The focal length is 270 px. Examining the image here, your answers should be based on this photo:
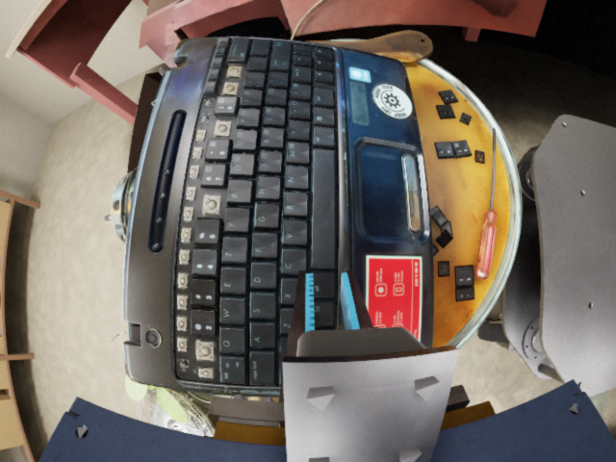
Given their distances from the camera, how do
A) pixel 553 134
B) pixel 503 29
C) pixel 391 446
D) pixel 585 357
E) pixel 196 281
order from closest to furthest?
pixel 391 446 < pixel 196 281 < pixel 585 357 < pixel 553 134 < pixel 503 29

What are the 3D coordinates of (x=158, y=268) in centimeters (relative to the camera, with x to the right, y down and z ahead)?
(-9.6, 2.4, 15.4)

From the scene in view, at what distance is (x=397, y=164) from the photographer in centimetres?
19.9

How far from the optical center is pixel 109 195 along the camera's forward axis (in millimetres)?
1132

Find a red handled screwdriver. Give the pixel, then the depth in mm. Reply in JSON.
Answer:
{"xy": [482, 256], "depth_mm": 190}

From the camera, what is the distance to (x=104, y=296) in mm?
1013

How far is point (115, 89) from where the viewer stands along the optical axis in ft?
2.458

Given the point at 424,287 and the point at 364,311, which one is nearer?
the point at 364,311

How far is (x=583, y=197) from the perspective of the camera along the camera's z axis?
0.292m

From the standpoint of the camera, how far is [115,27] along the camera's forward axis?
0.910 m

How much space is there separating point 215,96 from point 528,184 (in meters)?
0.605

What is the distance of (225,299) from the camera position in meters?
0.156

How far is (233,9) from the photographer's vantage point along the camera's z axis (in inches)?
36.25

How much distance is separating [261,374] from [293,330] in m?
0.081

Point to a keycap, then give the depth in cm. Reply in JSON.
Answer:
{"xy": [467, 276], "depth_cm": 19.8}

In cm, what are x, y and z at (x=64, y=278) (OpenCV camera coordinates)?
(-148.3, 29.0, 114.5)

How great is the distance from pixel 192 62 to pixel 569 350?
622mm

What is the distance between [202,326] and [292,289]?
0.202 feet
